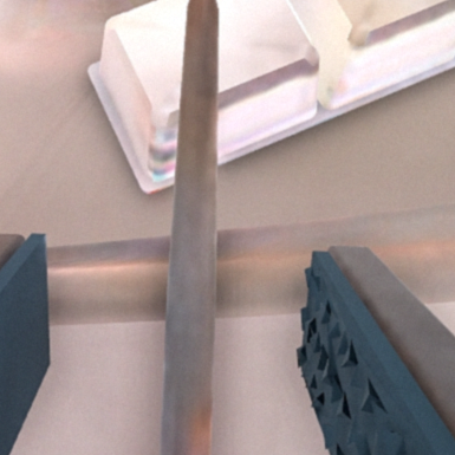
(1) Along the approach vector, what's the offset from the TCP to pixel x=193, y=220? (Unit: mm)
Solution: 8 millimeters
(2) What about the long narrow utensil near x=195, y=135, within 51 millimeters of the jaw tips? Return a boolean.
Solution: True
